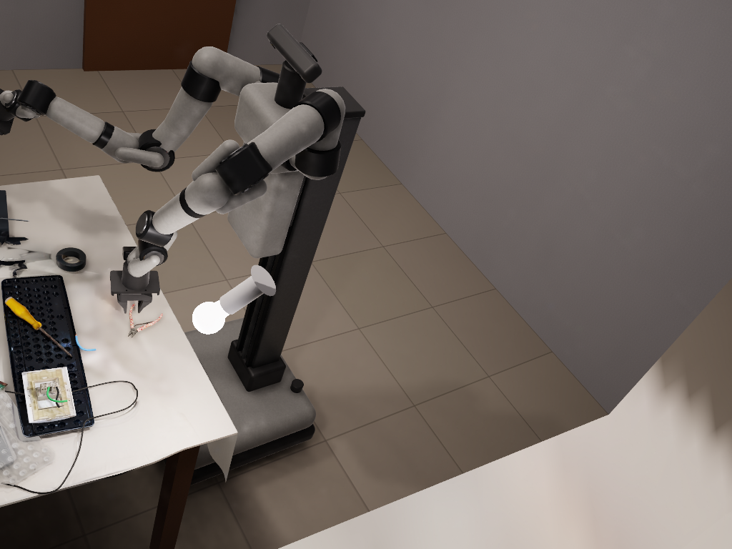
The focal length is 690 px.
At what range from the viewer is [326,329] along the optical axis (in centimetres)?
280.5

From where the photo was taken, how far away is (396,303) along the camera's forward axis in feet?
9.988

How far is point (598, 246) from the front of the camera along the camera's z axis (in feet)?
9.249

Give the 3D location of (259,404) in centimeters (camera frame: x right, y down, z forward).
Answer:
(-34.0, 41.2, 220.0)

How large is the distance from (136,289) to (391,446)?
4.209ft

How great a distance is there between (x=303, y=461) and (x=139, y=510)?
546mm

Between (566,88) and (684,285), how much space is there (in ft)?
2.968

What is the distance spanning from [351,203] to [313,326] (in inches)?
35.39

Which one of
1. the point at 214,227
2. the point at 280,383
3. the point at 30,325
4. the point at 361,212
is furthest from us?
the point at 361,212

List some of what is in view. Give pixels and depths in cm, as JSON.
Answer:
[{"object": "large yellow screwdriver", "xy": [10, 304], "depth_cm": 150.3}]

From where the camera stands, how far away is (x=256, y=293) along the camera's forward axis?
3.750 ft

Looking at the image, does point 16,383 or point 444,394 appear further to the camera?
point 444,394

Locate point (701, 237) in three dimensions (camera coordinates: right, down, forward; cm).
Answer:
(119.5, -13.1, 246.6)

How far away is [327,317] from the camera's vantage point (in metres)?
2.857

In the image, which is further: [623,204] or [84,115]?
[623,204]

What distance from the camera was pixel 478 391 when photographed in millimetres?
2810

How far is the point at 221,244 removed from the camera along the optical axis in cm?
298.7

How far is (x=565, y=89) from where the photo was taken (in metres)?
2.802
